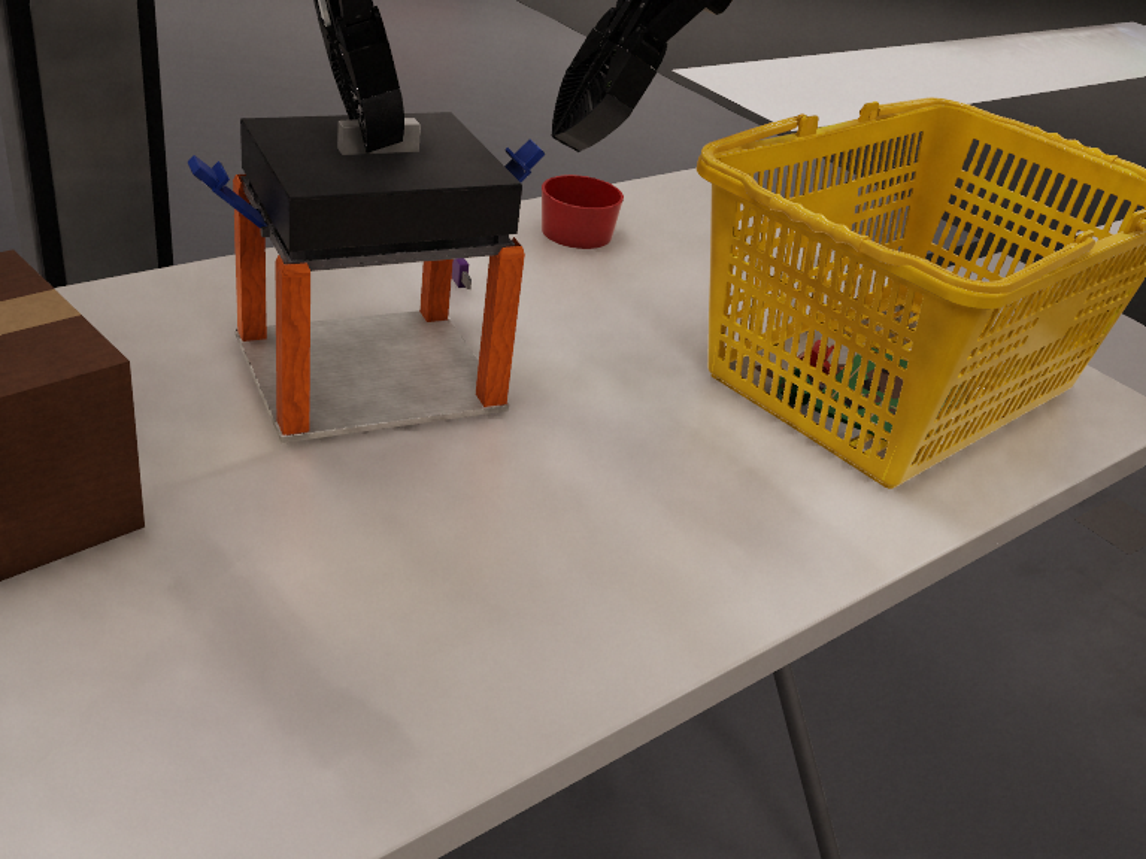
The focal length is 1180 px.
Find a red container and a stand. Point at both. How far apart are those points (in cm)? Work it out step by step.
Red container: pixel (597, 202), depth ≈ 117.3 cm
Stand: pixel (317, 391), depth ≈ 85.8 cm
Offset across the image ≈ 29.0 cm
Depth offset = 117.3 - 85.8 = 31.5 cm
Total distance = √(offset across the image² + depth offset²) = √(29.0² + 31.5²) = 42.8 cm
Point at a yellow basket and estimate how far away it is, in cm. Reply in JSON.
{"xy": [940, 300], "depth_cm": 75.2}
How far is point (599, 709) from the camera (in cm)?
65.0
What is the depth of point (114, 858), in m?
0.54
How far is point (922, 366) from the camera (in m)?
0.79
